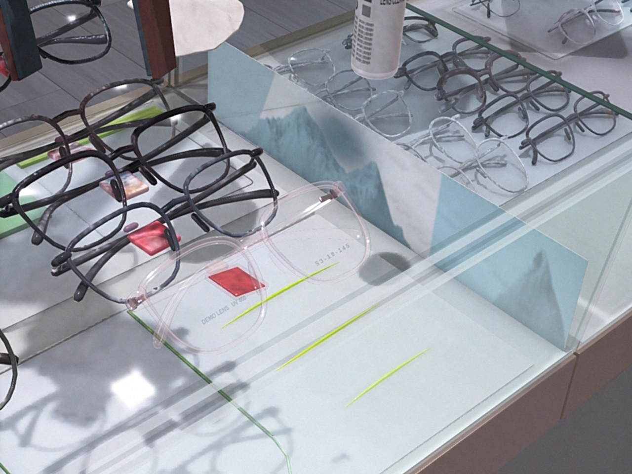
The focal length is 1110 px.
Which lies at the greater depth: the white spray bottle at (376, 42) or the black eyeglass frames at (59, 216)?
The white spray bottle

Camera-to-clear pink eyeglass frames at (224, 275) range? (Unit: cm)
Roughly 54.1 cm

Estimate the distance between the camera and the charcoal eyeglass frames at (117, 252). (Unit: cm)
Roughly 55.7 cm

Could you estimate how far the surface at (386, 39) is from the camera? (Unit: cm)
Roughly 73.2 cm

From where this photo was taken, how far away is the surface at (136, 191)? (Unit: cm)
Roughly 61.9 cm

How long would a straight line from the black eyeglass frames at (59, 216) to the clear pink eyeglass frames at (224, 275) be? (Unit: cm)
Roughly 10.5 cm

Need depth of the surface at (157, 51) from the camera. (Unit: cm)
Roughly 57.0 cm

